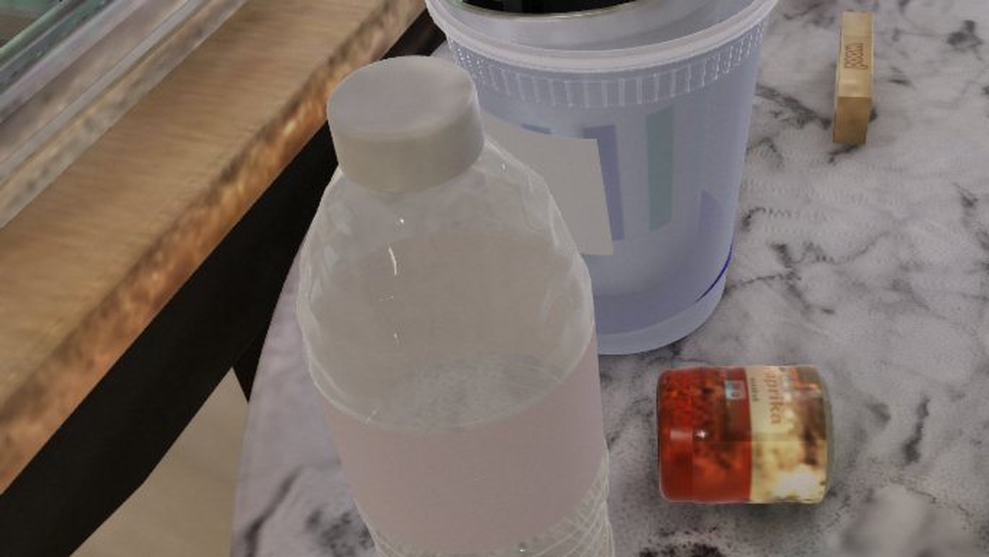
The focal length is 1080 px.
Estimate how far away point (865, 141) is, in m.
0.491
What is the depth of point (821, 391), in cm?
33.4
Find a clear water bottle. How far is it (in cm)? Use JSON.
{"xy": [508, 475], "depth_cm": 22.8}
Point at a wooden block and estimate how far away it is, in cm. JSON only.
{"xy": [852, 57], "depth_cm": 49.8}
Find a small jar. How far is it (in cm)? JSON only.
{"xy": [755, 457], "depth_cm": 33.1}
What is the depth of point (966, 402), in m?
0.384
